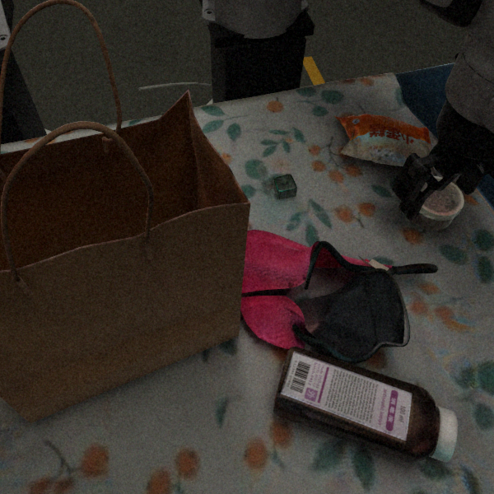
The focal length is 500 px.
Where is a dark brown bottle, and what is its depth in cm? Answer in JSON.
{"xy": [411, 412], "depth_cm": 43.4}
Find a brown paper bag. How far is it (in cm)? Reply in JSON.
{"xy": [13, 286], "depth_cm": 29.5}
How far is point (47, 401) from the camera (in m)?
0.44
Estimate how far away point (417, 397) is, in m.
0.44
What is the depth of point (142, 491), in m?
0.43
